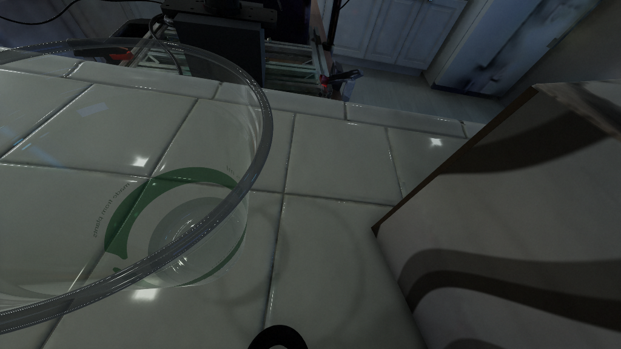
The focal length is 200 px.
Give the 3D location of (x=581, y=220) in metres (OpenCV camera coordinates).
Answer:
(0.076, 0.013, 0.057)

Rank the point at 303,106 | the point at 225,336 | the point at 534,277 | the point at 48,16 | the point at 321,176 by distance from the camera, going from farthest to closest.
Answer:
the point at 48,16 → the point at 303,106 → the point at 321,176 → the point at 225,336 → the point at 534,277

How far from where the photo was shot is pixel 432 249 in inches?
4.38

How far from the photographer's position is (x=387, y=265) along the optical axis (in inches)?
5.99

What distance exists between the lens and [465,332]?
99 mm

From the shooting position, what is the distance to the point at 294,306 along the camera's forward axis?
0.423 feet

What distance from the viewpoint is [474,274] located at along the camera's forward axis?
9.0 cm

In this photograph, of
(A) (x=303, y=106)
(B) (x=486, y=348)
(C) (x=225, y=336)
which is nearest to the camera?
(B) (x=486, y=348)

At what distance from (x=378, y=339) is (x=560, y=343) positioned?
0.09 meters

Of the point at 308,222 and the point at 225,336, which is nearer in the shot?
the point at 225,336

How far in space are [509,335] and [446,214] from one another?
0.05 m

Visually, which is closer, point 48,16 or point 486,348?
point 486,348

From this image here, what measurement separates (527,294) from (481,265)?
16 millimetres

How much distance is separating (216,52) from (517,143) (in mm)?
453

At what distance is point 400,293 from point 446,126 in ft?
0.72

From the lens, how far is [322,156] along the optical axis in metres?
0.21

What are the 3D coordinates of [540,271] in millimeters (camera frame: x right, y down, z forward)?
(77, 32, 68)

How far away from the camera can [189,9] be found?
0.36 meters

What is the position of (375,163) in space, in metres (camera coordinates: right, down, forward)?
(0.068, -0.012, 0.210)

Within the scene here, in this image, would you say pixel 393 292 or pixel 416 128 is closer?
pixel 393 292

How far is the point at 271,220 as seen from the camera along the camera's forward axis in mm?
159

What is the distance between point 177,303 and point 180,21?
41.9cm

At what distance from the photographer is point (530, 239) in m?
0.07
